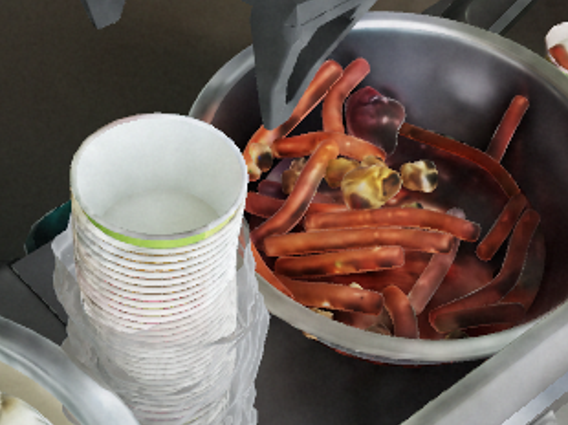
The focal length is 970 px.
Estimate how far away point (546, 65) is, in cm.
88.2
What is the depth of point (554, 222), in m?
0.880
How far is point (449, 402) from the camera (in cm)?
58.3
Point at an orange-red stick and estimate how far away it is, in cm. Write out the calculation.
Position in the image: (303, 244)
Edges: (264, 242), (454, 240)
Apparent size = √((454 − 264)² + (242 − 240)²) = 190 px
Real size ≈ 15.1 cm
Distance from the camera = focal length × real size ÷ apparent size = 970 × 15.1 ÷ 190 = 77.1 cm
